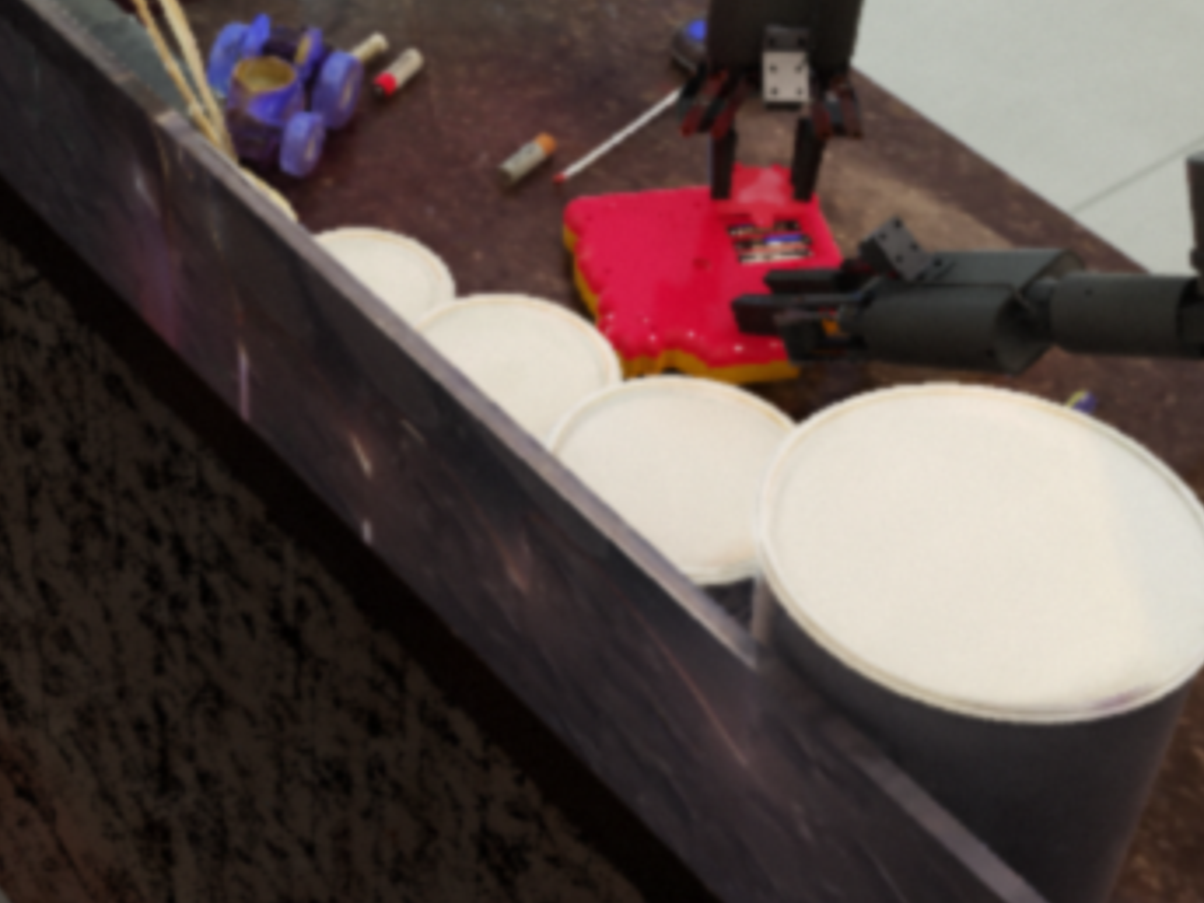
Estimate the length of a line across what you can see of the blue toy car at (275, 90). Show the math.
Real size: about 10.3 cm
Opposite edges: (210, 66), (349, 118)
Apparent size = sqrt((349 - 210)^2 + (118 - 66)^2) = 148 px
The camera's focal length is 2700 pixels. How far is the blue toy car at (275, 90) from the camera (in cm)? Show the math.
Depth = focal length * real size / apparent size = 2700 * 10.3 / 148 = 187.9 cm
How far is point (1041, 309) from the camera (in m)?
1.513
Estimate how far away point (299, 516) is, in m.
1.626
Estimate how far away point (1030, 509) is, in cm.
128.8
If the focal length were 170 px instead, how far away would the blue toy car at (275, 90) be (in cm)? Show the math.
Depth = focal length * real size / apparent size = 170 * 10.3 / 148 = 11.8 cm
